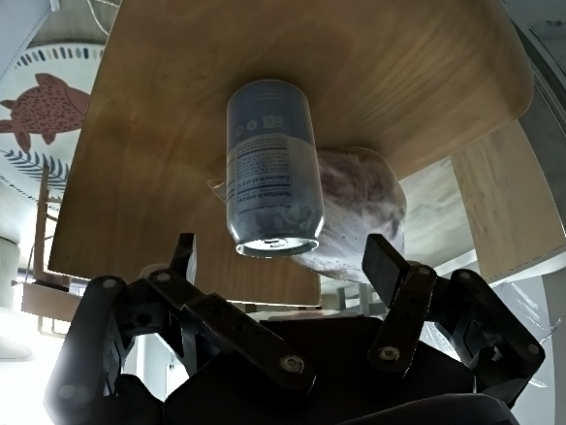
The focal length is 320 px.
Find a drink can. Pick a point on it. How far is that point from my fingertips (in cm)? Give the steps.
Where the fingertips would meet: at (279, 241), depth: about 16.7 cm
Drink can: at (286, 147), depth: about 20.2 cm
Ahead = object depth - fingertip depth = 20.2 - 16.7 = 3.5 cm
Right of the fingertips: about 0.8 cm
Down from the fingertips: about -5.3 cm
Distance = sqrt(ahead^2 + right^2 + down^2) = sqrt(3.5^2 + 0.8^2 + (-5.3)^2) = 6.4 cm
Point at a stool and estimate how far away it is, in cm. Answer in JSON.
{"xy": [60, 307], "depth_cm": 117.0}
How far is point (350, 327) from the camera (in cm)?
8.7
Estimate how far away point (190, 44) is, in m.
0.20
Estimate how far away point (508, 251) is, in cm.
75.4
